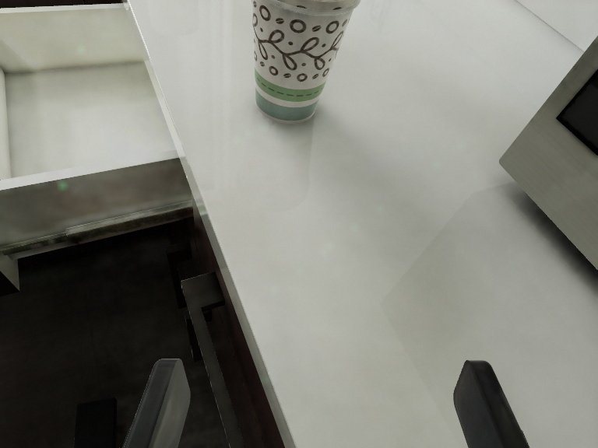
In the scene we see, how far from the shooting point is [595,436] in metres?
0.247

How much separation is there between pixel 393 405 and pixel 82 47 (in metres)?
0.636

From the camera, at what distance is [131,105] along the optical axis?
1.877 ft

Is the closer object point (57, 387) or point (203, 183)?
point (203, 183)

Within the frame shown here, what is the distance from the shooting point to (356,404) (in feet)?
0.769

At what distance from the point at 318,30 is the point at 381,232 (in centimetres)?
16.3

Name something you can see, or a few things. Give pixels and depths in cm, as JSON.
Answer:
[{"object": "white patterned paper cup", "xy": [301, 46], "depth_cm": 30.0}]

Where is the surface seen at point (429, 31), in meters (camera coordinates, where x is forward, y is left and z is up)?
(0.529, -0.178, 0.263)

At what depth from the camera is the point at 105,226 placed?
1.433 ft

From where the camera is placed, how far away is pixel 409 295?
0.932 feet

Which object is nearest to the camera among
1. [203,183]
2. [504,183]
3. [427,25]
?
[203,183]

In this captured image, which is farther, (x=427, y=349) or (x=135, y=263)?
(x=135, y=263)

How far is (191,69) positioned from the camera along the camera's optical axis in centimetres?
39.6

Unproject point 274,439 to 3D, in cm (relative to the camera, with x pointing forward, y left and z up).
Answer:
(32.0, 2.0, -17.8)

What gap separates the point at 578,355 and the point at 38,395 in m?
1.126

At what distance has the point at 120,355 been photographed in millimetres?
1036

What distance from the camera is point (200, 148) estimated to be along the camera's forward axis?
0.335 m

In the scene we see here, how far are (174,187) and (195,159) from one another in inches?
5.25
